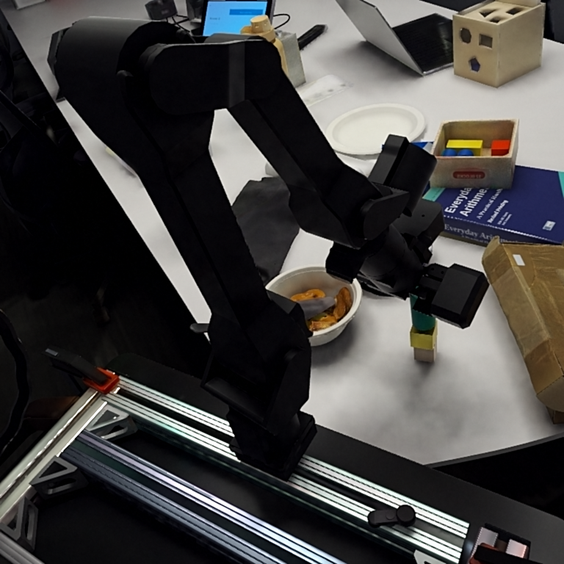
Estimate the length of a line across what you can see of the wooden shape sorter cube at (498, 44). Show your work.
Physical span ≈ 19.9 cm
Edge pixels: (453, 42), (542, 46)
Apparent span = √((542 - 453)² + (46 - 42)²) = 89 px
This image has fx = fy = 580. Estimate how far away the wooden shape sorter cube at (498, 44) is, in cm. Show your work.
Depth = focal length × physical span / apparent span = 580 × 19.9 / 89 = 129.7 cm
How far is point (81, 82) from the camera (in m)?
0.317
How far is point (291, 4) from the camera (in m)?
2.129
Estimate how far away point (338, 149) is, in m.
1.242
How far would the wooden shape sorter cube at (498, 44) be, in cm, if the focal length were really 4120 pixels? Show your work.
Depth = focal length × physical span / apparent span = 4120 × 19.9 / 89 = 921.2 cm
